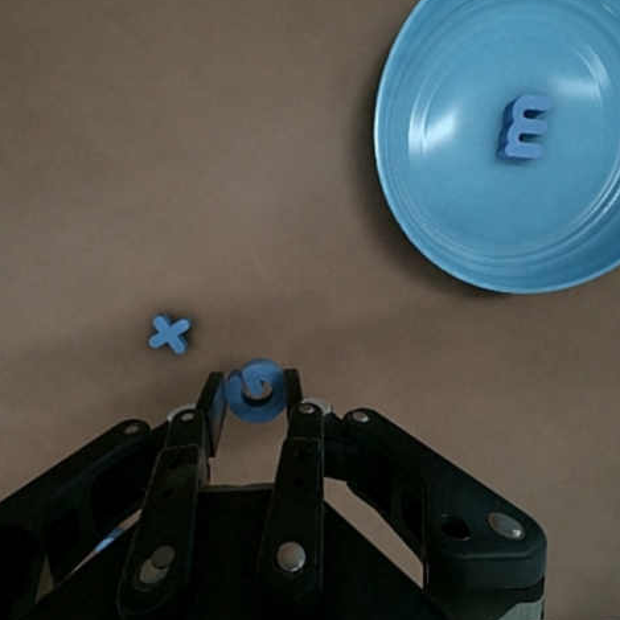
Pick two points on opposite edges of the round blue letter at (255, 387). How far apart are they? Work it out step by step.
Actual size ≈ 3.3 cm
Edge pixels: (255, 358), (255, 423)
Apparent size = 423 - 358 = 65 px
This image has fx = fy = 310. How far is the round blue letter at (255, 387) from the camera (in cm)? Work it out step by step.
Distance from the camera = focal length × actual size / apparent size = 310 × 3.3 / 65 = 15.7 cm
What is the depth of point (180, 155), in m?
0.20
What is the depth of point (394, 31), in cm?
19.3
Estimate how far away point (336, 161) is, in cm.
20.3
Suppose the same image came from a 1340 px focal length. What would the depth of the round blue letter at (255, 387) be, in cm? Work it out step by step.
Distance from the camera = focal length × actual size / apparent size = 1340 × 3.3 / 65 = 68.0 cm
